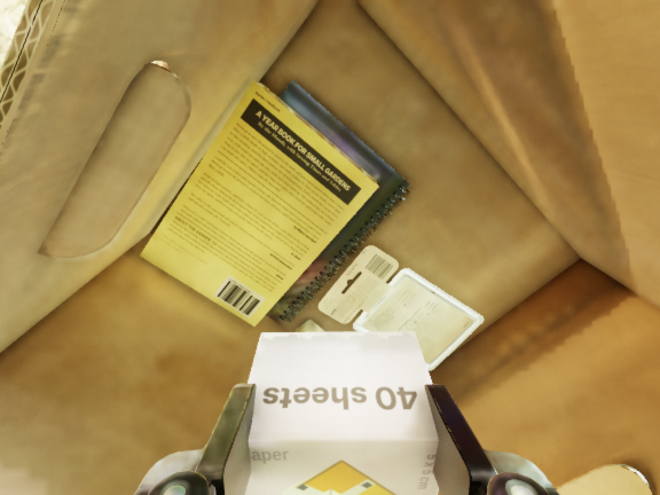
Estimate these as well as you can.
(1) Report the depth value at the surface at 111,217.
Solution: Depth: 16.2 centimetres.
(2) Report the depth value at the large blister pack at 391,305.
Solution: Depth: 38.3 centimetres.
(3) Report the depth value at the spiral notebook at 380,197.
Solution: Depth: 34.4 centimetres.
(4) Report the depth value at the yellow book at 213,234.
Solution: Depth: 32.6 centimetres.
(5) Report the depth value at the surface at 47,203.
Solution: Depth: 12.9 centimetres.
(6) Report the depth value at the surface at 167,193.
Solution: Depth: 31.7 centimetres.
